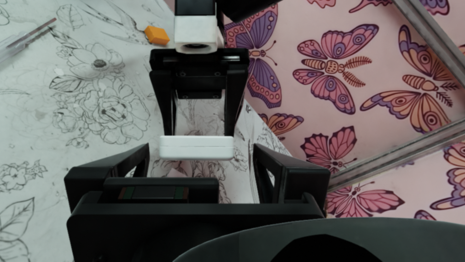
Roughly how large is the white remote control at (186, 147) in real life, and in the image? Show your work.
True size ≈ 5.0 cm
Edge pixels: (159, 147), (233, 148)
Size in the image = √((233 - 159)² + (148 - 147)²) = 74 px
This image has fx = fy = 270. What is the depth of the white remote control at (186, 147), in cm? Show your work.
Depth = focal length × true size / size in the image = 270 × 5.0 / 74 = 18.2 cm
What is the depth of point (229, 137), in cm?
17.9
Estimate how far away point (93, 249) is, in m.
0.109
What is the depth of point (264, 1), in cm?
28.6
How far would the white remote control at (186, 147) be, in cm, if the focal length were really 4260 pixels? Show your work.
Depth = focal length × true size / size in the image = 4260 × 5.0 / 74 = 287.8 cm
